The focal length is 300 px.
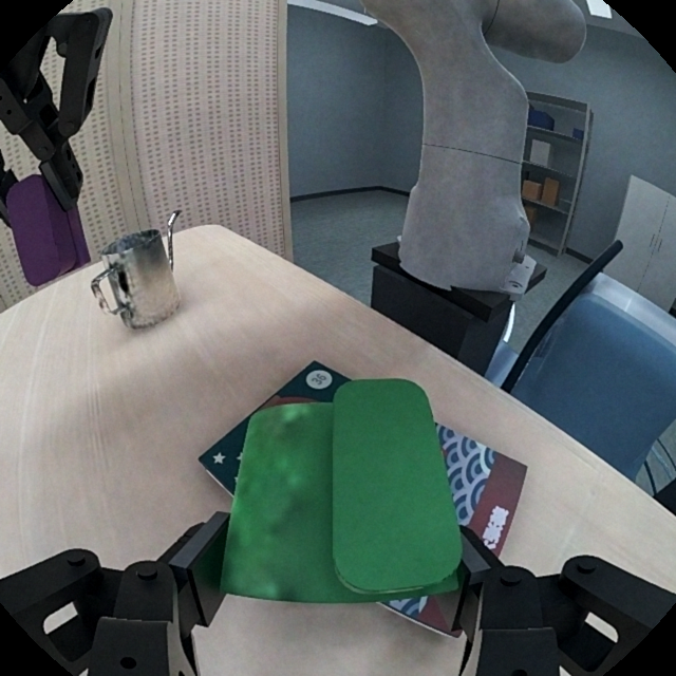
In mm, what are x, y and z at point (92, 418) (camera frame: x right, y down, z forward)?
(-182, 60, 160)

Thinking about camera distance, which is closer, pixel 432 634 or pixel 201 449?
pixel 432 634

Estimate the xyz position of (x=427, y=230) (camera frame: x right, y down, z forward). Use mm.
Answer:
(91, -110, 280)

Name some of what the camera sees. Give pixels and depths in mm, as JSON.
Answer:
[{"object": "green block", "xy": [323, 523], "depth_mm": 64}, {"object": "purple toy block", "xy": [35, 220], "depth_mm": 85}, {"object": "silver metal pot", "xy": [135, 266], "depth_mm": 213}]

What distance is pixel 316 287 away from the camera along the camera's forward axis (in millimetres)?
305

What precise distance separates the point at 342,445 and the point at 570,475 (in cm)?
16.9

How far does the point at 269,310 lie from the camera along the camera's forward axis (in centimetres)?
27.1

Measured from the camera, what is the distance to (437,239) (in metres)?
0.274

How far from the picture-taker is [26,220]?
0.268ft

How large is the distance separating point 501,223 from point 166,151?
84.9 cm

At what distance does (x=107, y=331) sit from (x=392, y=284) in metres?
0.325

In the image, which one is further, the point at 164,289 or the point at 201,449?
the point at 164,289

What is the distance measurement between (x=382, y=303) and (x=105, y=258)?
314 millimetres

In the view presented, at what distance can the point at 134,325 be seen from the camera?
0.791ft

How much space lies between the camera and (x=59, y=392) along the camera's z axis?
0.174 metres

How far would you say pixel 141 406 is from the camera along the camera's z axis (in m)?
0.175

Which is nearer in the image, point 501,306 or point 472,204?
point 472,204

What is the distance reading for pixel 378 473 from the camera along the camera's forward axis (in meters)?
0.062
